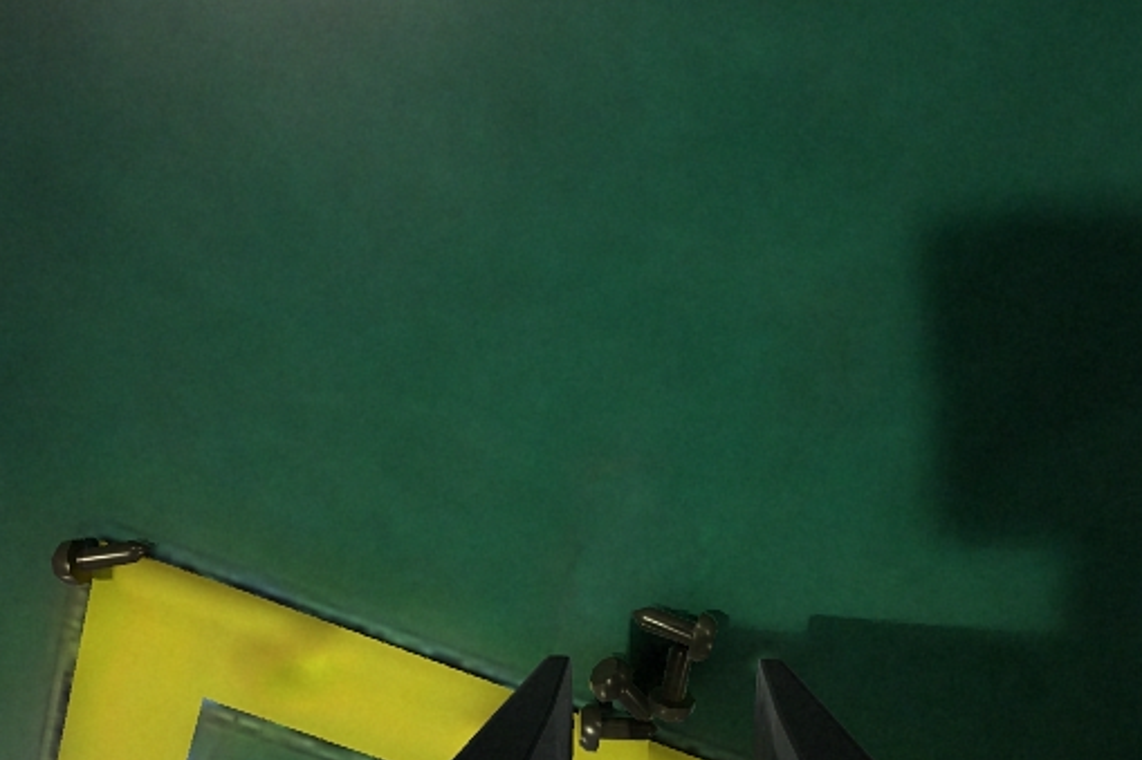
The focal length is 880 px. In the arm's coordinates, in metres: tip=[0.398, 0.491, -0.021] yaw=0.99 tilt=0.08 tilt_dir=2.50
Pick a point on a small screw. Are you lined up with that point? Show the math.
Small screw: at (678, 628)
Where the gripper would land: (663, 625)
Error right in the picture ~ 0.003 m
Error up in the picture ~ -0.001 m
Picture right, in the arm's axes = (cos(yaw), sin(yaw)) = (cos(0.99), sin(0.99)) = (0.549, 0.836)
Picture up, in the arm's axes = (-sin(yaw), cos(yaw)) = (-0.836, 0.549)
Move = error right * picture right + error up * picture up = 0.003 * (0.549, 0.836) + (-0.001) * (-0.836, 0.549) = (0.002, 0.002) m
New position = tip + move = (0.398, 0.491) + (0.002, 0.002) = (0.400, 0.493) m
Length of the move = sqrt(0.002**2 + 0.002**2) = 0.003 m
Lined up (within 0.02 m)? 0.003 < 0.02, so yes
